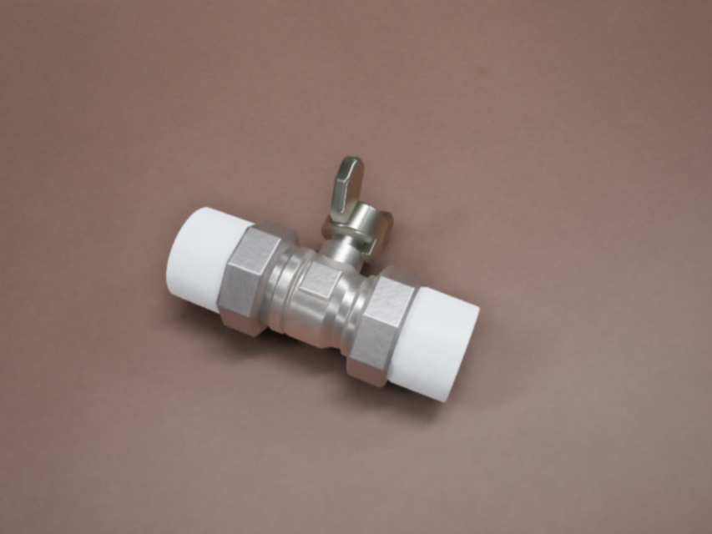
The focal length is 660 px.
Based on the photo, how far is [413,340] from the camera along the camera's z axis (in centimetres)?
18.7

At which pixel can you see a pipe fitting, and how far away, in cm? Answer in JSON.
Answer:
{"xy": [411, 329], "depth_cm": 18.7}

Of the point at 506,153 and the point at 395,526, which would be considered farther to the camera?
the point at 506,153

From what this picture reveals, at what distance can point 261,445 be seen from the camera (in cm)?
20.2

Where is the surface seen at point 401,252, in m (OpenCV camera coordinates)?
(0.016, -0.005, 0.237)

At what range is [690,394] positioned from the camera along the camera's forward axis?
213mm

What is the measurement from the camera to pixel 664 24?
0.299 meters

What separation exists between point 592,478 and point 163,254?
159mm

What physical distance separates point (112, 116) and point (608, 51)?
0.213 m

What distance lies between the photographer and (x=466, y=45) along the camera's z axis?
290 millimetres

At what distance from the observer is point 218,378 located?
212mm

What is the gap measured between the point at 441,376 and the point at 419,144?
10.9 cm

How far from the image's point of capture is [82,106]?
0.879 feet

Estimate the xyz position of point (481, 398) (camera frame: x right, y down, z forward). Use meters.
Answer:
(0.040, 0.042, 0.211)

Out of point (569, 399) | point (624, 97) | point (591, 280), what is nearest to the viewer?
point (569, 399)

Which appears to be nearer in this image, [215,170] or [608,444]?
[608,444]

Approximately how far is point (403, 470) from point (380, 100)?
149 mm

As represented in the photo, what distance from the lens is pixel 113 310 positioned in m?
0.223
